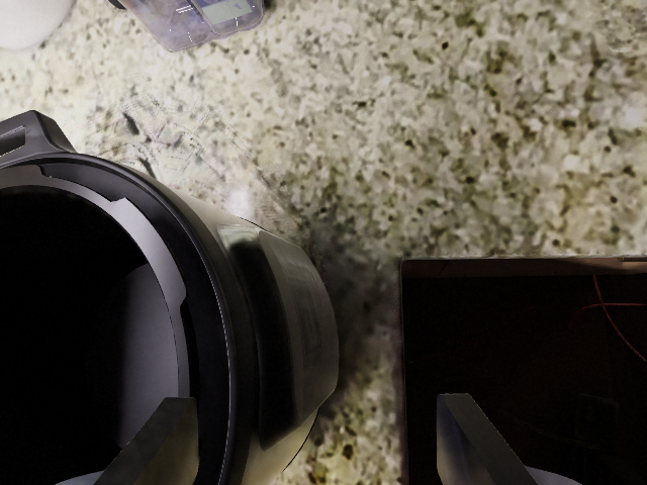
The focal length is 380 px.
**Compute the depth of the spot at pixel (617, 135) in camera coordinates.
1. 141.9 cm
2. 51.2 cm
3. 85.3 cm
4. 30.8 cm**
4. 30.8 cm

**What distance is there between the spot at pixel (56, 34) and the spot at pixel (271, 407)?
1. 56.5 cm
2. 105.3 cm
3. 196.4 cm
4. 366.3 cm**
1. 56.5 cm

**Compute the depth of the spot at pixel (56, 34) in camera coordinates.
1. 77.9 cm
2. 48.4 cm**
2. 48.4 cm

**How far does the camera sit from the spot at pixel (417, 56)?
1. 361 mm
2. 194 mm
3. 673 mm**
1. 361 mm

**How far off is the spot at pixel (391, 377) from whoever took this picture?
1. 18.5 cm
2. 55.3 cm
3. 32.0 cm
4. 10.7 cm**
3. 32.0 cm

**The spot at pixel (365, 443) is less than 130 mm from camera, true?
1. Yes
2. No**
2. No

